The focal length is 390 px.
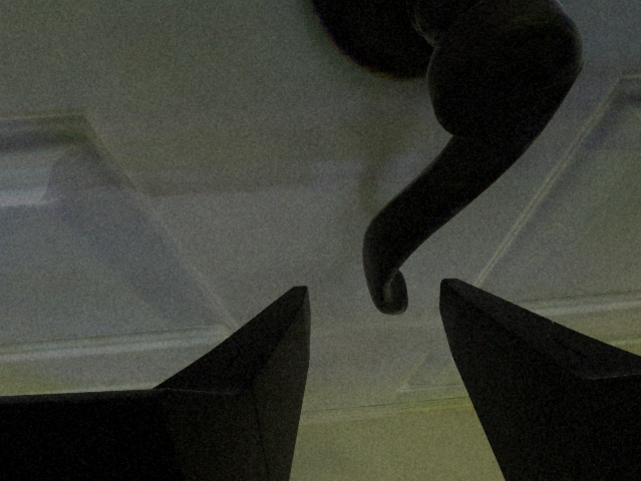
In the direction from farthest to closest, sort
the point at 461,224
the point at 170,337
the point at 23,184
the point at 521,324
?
the point at 170,337, the point at 461,224, the point at 23,184, the point at 521,324

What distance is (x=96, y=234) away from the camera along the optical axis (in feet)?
0.637

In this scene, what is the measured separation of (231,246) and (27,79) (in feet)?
0.349

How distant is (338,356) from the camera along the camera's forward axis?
1.336 ft

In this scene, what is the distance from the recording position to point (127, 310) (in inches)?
10.40

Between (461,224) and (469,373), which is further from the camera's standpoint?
(461,224)

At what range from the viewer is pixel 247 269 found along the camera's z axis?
226 mm

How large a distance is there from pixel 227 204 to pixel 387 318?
0.616ft

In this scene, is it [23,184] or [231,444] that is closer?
[231,444]

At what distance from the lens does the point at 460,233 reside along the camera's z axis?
0.209 m

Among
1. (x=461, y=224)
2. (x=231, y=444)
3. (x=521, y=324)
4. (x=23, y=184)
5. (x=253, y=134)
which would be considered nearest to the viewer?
(x=231, y=444)

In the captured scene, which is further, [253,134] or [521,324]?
[253,134]

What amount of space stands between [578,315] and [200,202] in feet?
1.137

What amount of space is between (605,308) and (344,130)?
0.332m

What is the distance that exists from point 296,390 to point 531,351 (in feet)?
0.161

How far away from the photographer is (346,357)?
41.3 cm

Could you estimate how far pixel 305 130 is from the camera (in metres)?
0.141

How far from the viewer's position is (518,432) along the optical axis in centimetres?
6.9

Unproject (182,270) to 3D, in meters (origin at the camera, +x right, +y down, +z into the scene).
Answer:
(-0.085, 0.019, 0.241)

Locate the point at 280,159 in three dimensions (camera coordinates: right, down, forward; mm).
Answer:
(-15, -31, 152)

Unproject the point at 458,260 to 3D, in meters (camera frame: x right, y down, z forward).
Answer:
(0.085, 0.012, 0.235)

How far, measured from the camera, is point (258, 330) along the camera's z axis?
0.078m

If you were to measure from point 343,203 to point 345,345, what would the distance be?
22.8cm
